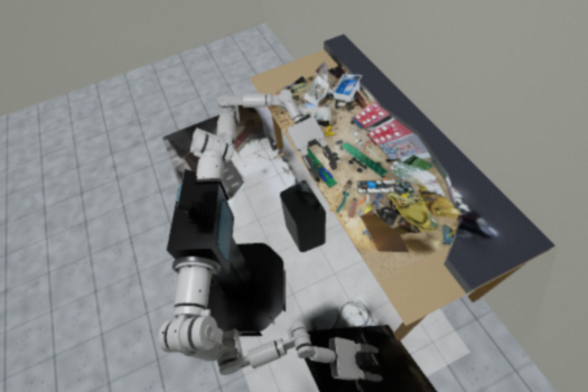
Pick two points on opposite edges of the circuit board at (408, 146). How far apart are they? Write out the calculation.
True span ≈ 19.9 cm
Edge pixels: (386, 154), (422, 142)
Span in pixels = √((422 - 386)² + (154 - 142)²) = 38 px
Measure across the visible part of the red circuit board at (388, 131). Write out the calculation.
True span ≈ 20.2 cm
Edge pixels: (369, 138), (404, 126)
Span in pixels = √((404 - 369)² + (138 - 126)²) = 37 px
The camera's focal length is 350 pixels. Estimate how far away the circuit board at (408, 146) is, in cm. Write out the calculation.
Depth = focal length · true span / span in pixels = 350 · 19.9 / 38 = 183.3 cm
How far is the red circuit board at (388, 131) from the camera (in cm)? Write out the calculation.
Depth = focal length · true span / span in pixels = 350 · 20.2 / 37 = 191.1 cm
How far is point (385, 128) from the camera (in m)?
1.849
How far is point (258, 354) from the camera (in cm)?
140.3
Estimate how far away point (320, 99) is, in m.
2.012
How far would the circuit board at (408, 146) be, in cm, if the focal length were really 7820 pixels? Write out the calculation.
Depth = focal length · true span / span in pixels = 7820 · 19.9 / 38 = 4095.2 cm
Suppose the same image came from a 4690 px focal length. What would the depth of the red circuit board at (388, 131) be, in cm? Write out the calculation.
Depth = focal length · true span / span in pixels = 4690 · 20.2 / 37 = 2560.5 cm
